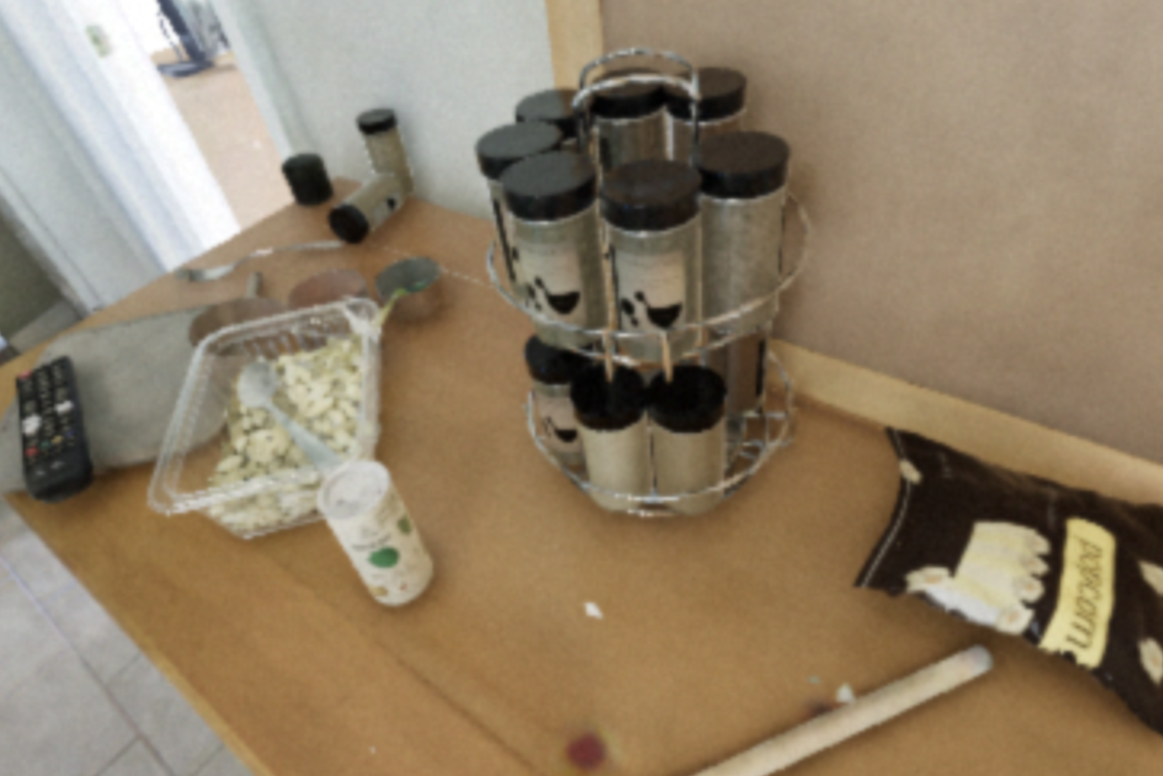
Question: 0.8 inches wide hole, the white patterned cylinder shaker pass or not
Yes or no?
Answer: No.

Question: Give the depth of the white patterned cylinder shaker relative to the camera. Report lengths in inches. Leave out the unit.
Answer: 14.7

Question: How far back from the lens is the dark snack bag? Report lengths in inches. Leave out the unit.
Answer: 14.4

